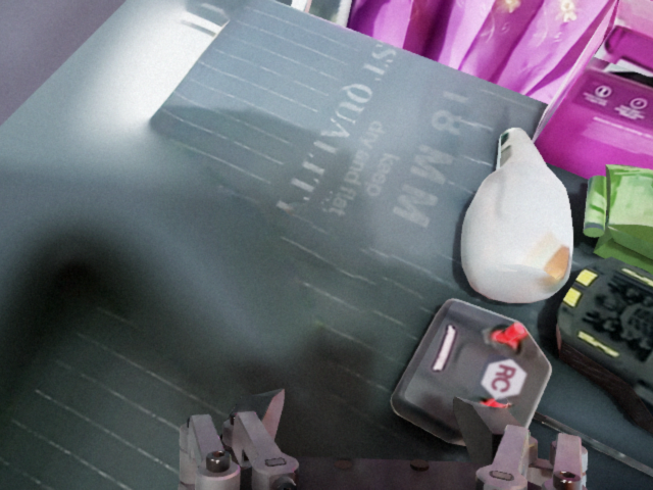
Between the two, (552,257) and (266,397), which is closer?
(266,397)

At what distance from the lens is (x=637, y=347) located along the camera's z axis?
293mm

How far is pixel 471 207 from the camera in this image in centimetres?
33.7

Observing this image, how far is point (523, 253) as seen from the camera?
298 mm

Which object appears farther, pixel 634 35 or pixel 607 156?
pixel 607 156

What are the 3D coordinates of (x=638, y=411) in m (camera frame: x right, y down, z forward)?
(0.186, 0.100, 0.302)

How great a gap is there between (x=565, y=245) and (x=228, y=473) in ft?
0.863

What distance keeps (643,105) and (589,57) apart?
0.157 ft

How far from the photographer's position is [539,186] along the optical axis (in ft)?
1.050

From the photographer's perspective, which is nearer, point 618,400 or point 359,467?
point 359,467

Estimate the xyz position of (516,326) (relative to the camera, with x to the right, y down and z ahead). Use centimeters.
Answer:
(11.2, 4.8, 29.6)

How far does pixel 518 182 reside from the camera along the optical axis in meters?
0.323

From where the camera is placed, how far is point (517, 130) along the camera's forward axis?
15.62 inches

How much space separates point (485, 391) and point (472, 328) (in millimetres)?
38

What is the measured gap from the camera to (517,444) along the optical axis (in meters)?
0.132

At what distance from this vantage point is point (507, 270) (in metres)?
0.304

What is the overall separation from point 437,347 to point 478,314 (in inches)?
1.38
